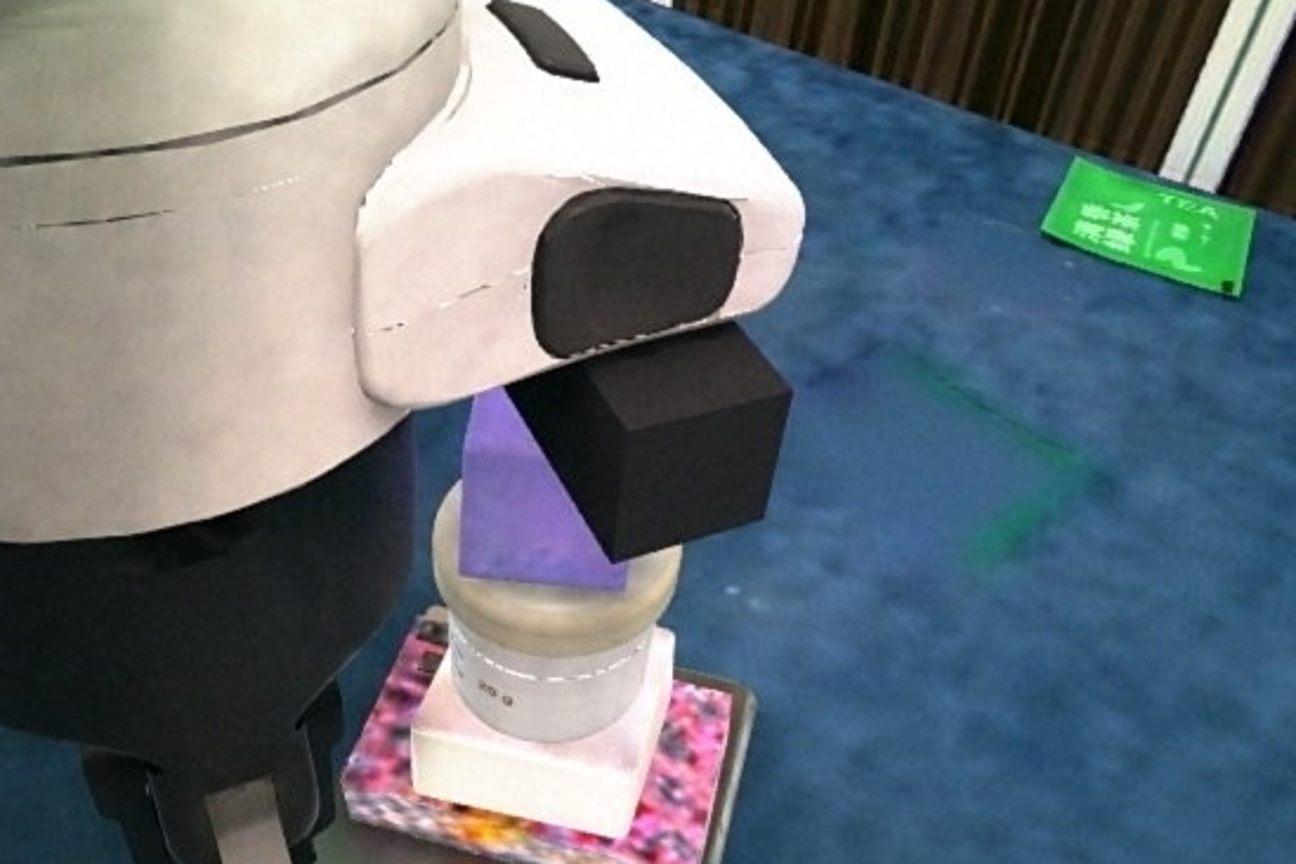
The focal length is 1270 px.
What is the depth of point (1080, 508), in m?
0.486
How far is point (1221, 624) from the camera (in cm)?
45.0
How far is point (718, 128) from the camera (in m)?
0.172
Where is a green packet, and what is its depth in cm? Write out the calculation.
Pixel: (1091, 199)
Edges: (1055, 196), (1246, 254)
Size in pixels = √((1246 − 1055)² + (254 − 196)²) = 200 px
Physical size ≈ 9.9 cm
Distance = focal length × physical size ÷ size in pixels = 1270 × 9.9 ÷ 200 = 62.9 cm
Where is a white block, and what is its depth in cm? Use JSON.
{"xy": [605, 782], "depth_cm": 29.5}
